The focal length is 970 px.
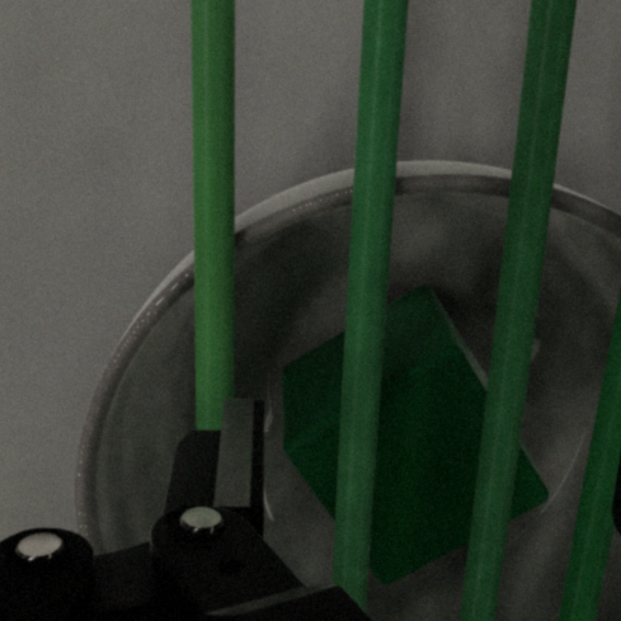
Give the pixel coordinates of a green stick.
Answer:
[360, 404]

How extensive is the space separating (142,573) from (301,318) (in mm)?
166

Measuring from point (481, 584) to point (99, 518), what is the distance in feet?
0.286

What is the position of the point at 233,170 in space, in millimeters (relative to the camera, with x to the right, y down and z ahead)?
(-15, -26, 183)

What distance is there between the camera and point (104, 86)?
0.262 metres

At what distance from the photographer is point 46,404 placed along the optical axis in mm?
293

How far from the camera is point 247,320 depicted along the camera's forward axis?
27.0 cm

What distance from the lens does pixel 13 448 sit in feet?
0.978

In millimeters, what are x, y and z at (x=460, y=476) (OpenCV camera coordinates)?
(37, 41, 238)

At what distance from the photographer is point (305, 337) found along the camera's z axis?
11.00 inches

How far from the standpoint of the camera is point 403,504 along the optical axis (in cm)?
24.0

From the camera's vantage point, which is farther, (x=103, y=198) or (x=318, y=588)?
(x=103, y=198)

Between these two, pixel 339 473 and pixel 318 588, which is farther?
pixel 339 473

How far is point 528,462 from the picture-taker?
0.781ft

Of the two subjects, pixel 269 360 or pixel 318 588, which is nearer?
pixel 318 588

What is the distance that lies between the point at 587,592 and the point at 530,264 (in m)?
0.079

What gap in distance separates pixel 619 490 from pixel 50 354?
180 millimetres

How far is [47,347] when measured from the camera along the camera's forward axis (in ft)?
0.941
